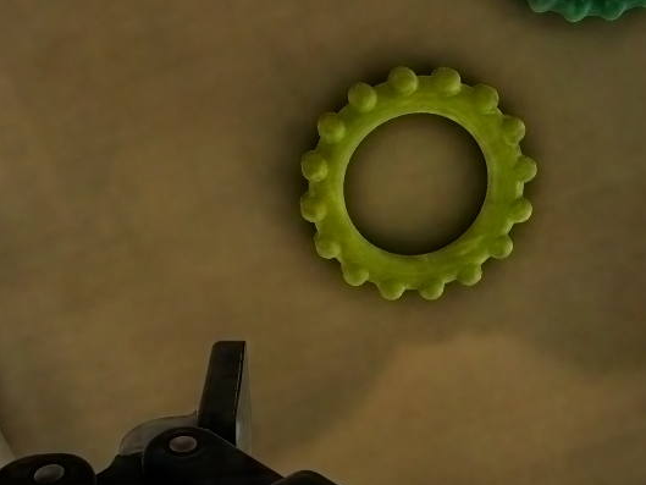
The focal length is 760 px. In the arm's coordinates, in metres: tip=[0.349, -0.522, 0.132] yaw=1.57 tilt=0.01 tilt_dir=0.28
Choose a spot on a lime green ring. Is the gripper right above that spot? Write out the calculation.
Lime green ring: at (391, 279)
Spot straight below the gripper: (404, 270)
Gap right in the picture ≈ -0.004 m
Gap up in the picture ≈ -0.002 m
Picture right, in the arm's axes = (cos(yaw), sin(yaw)) = (cos(1.57), sin(1.57)) = (0.001, 1.000)
Picture up, in the arm's axes = (-sin(yaw), cos(yaw)) = (-1.000, 0.001)
Move = gap right × picture right + gap up × picture up = -0.004 × (0.001, 1.000) + (-0.002) × (-1.000, 0.001) = (0.002, -0.004) m
New position = tip + move = (0.349, -0.522) + (0.002, -0.004) = (0.351, -0.526) m
Distance to move = √(0.002² + (-0.004)²) = 0.004 m
Lined up (within 0.02 m)? 0.004 < 0.02, so yes
